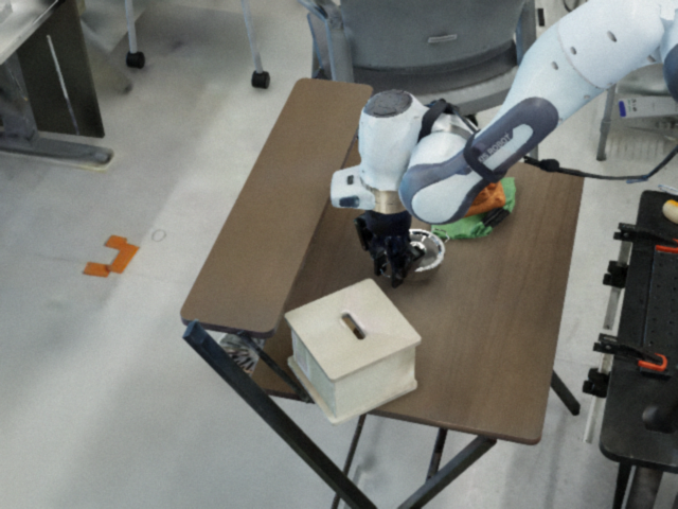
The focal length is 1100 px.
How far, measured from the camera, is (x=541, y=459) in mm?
2423

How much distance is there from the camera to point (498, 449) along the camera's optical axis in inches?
96.33

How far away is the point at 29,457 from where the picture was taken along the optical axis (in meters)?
2.464

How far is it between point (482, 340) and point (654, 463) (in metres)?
0.326

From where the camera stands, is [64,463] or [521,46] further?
[521,46]

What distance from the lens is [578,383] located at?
8.449 feet

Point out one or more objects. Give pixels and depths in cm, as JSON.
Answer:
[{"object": "wooden box", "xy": [334, 361], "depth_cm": 156.9}]

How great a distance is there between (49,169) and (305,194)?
1607 millimetres

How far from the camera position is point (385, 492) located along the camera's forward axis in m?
2.373

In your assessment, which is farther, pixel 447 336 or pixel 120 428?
pixel 120 428

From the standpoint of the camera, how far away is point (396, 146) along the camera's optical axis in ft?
5.152

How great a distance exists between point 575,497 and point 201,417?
0.852 meters

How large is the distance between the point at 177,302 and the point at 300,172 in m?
1.041

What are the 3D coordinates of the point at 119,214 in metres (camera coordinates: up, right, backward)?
(0.110, -0.608, -3.049)

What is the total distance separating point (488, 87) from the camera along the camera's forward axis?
2646 mm

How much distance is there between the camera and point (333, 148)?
1.893m

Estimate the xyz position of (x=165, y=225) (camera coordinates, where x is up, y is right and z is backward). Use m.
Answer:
(0.080, -0.473, -3.013)

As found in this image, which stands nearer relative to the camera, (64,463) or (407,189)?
(407,189)
